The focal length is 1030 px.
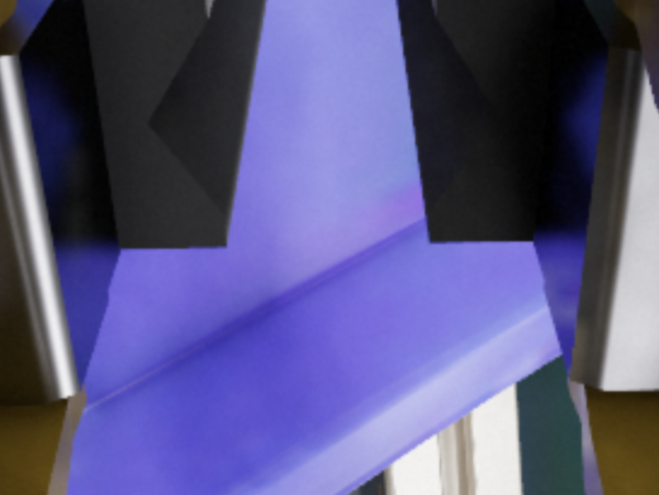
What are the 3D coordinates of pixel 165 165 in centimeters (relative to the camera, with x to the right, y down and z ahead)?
(-1.1, -0.6, 7.0)

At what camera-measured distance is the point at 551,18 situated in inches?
2.49

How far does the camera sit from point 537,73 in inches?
2.58

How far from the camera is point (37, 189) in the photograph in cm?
5.5

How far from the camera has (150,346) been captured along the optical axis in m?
0.20

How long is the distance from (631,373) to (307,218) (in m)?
0.15

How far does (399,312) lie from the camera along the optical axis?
0.21 m

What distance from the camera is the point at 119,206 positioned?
0.235 ft

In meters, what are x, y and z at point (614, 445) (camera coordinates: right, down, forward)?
(0.016, 0.011, 0.059)

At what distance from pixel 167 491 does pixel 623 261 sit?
0.14m

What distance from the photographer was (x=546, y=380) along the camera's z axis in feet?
0.91

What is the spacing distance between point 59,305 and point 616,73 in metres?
0.03

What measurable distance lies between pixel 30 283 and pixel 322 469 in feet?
0.45

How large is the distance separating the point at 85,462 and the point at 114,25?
0.14 m

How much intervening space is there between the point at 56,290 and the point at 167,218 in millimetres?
14

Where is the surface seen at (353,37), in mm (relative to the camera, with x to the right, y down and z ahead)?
(5, -43, 208)

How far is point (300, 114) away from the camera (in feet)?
0.67

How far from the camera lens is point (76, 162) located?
0.06 meters
